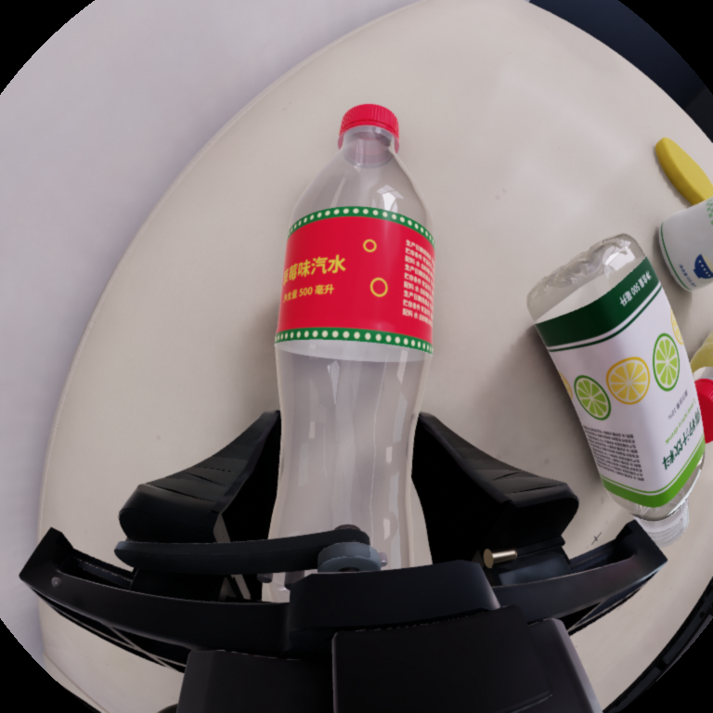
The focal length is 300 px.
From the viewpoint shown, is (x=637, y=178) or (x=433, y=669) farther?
(x=637, y=178)

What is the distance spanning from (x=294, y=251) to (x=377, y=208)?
0.031 meters

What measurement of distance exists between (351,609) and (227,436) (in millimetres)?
140

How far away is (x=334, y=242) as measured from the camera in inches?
3.50

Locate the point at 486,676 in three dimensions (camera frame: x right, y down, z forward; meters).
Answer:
(0.010, 0.026, 0.013)

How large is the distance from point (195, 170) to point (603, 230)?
28.4 cm

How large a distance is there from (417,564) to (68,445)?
0.814 ft

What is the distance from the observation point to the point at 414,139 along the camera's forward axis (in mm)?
158

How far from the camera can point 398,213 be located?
91 mm

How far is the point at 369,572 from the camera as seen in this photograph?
0.081 feet

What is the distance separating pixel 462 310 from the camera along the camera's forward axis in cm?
14.6

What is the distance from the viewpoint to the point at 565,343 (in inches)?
4.46

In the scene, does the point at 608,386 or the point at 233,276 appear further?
the point at 233,276

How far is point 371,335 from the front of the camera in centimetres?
8.5

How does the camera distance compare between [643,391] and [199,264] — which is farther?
[199,264]

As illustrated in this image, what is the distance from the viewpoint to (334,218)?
90 millimetres

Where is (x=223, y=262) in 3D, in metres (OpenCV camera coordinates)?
(-0.074, -0.052, 0.153)
